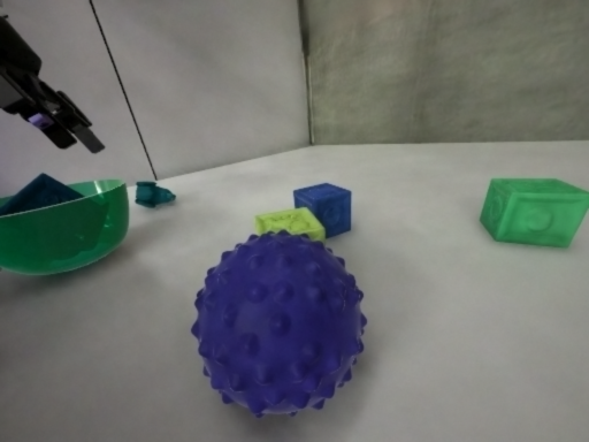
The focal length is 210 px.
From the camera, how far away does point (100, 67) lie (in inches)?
22.74

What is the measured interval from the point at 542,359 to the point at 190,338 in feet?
0.71

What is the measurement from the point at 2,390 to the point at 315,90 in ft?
4.55

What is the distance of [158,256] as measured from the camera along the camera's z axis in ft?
0.86

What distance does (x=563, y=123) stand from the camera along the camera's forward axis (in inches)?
26.75

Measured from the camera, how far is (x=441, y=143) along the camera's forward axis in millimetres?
898

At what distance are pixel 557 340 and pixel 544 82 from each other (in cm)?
98.4

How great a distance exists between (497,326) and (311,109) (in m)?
1.34

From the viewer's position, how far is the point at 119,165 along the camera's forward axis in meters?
0.65

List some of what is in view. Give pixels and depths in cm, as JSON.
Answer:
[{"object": "teal toy", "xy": [153, 193], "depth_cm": 43.1}, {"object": "green bowl", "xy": [101, 211], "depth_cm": 23.5}, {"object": "green block", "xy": [553, 205], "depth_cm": 19.4}, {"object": "purple ball", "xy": [273, 305], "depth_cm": 7.6}]

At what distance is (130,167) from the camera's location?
67.3 centimetres

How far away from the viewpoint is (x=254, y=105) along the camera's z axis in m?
0.95

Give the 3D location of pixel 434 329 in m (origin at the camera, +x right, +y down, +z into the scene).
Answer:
(0.092, 0.072, 0.140)

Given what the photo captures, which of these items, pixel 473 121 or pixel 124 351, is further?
pixel 473 121

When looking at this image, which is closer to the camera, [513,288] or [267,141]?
[513,288]

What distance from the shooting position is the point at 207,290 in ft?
0.30

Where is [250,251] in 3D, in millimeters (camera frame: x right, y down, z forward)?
(-20, 14, 95)

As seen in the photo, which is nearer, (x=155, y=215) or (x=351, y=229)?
(x=351, y=229)
